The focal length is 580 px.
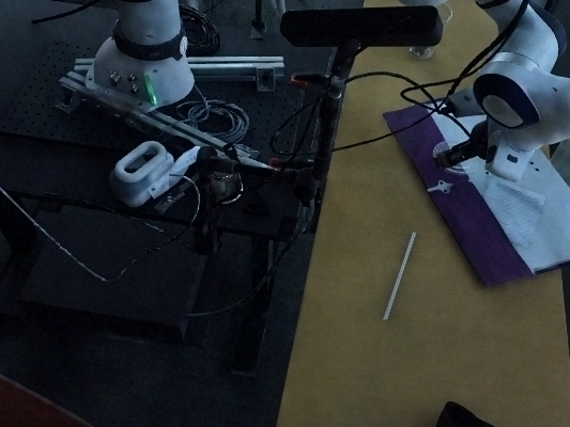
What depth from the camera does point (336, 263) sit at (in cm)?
106.5

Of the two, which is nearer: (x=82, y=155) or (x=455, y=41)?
(x=82, y=155)

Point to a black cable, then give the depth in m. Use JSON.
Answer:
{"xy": [203, 52], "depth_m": 1.378}

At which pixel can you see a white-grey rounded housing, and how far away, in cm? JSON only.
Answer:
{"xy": [152, 176], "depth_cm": 108.0}

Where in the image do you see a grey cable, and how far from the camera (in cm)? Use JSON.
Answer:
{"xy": [231, 136], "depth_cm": 119.8}

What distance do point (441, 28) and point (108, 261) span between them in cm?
138.4

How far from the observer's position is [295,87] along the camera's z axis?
1.32 metres

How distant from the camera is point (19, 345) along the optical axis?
170.9cm

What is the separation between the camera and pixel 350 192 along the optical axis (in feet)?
3.82

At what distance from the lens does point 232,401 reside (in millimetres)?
1639

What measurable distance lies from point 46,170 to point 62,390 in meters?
0.77

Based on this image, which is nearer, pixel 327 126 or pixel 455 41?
pixel 327 126

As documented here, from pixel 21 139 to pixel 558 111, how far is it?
101.6 cm

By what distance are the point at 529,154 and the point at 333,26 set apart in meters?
0.52

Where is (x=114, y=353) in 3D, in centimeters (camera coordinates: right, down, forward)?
(-49.9, 41.3, 170.7)

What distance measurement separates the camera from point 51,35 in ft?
4.64

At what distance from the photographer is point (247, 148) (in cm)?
119.6

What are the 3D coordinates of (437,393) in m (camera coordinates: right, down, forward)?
(0.245, 0.289, 0.928)

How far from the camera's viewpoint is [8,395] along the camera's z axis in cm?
117.9

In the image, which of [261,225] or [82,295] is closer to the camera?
[261,225]
